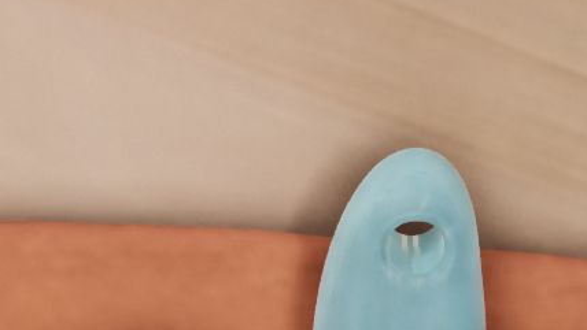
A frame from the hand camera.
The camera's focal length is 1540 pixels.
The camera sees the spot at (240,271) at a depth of 17.5 centimetres.
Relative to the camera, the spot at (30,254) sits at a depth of 17.6 centimetres.
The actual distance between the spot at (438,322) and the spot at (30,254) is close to 4.7 centimetres.
